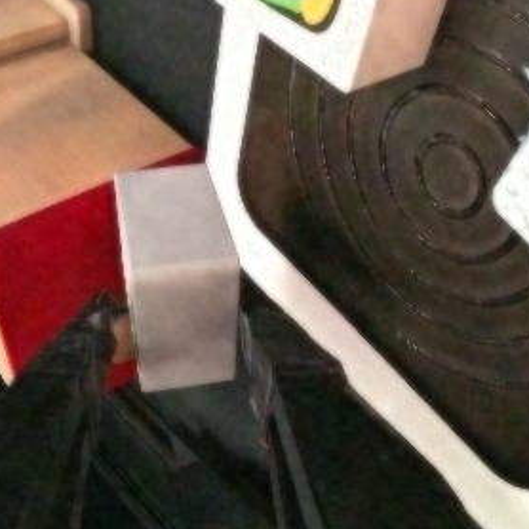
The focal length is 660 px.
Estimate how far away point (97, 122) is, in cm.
25.1
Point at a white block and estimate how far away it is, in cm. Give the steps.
Position in the image: (202, 330)
Endpoints: (169, 167), (196, 384)
Size in pixels = sqrt((196 - 169)^2 + (384 - 167)^2) = 219 px
True size: about 4.8 cm
Distance from the camera = focal length * true size / size in pixels = 660 * 4.8 / 219 = 14.5 cm
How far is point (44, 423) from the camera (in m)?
0.100
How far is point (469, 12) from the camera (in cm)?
10.0
